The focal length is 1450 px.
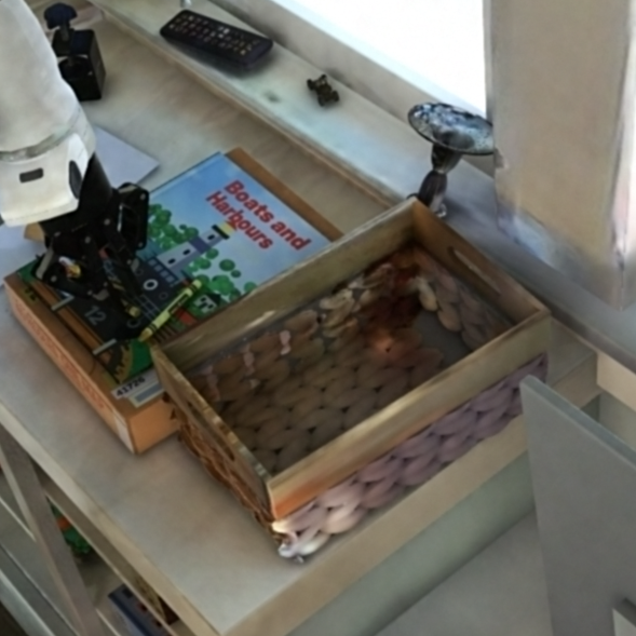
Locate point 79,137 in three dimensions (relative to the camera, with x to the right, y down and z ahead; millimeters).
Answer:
(-200, -151, 1215)

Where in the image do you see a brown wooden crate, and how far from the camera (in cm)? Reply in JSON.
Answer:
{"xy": [265, 430], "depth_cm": 133.6}

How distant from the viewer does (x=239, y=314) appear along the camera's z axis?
4.271ft

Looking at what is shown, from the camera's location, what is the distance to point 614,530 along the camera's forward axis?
105.7 cm

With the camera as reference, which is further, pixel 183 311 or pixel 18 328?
pixel 18 328

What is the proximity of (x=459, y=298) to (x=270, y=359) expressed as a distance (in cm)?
18.5

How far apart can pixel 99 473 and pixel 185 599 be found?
0.554 feet

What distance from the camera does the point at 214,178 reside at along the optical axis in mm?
1511

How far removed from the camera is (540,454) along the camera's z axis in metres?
1.085

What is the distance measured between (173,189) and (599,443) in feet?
2.121

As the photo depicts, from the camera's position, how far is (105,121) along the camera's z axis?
171.0 centimetres

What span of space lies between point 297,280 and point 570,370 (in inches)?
10.57

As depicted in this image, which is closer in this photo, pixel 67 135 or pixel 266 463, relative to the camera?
pixel 67 135

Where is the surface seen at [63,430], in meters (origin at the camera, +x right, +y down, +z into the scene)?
(-0.245, 0.108, 1.382)

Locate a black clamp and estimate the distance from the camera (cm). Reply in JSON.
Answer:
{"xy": [59, 16], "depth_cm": 166.7}

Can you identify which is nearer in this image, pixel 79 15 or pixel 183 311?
pixel 183 311

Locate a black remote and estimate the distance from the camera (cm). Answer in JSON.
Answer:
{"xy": [183, 28], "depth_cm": 165.7}

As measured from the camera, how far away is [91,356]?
1368 mm

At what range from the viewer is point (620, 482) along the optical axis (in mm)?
1013

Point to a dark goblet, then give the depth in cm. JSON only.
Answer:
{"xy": [435, 183], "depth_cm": 139.6}

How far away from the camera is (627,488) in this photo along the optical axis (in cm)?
100.9
